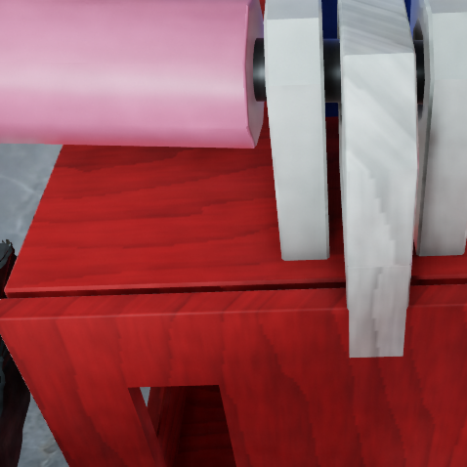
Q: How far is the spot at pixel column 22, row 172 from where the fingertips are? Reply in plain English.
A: The distance from the fingertips to the spot at pixel column 22, row 172 is 16.9 centimeters.
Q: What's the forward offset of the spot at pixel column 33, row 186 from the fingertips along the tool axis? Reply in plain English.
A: Looking down the gripper's axis, the fingertips are behind the spot at pixel column 33, row 186 by 11.6 centimeters.
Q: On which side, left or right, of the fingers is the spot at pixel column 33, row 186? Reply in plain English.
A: Horizontally, the spot at pixel column 33, row 186 is offset from the gripper to the left.
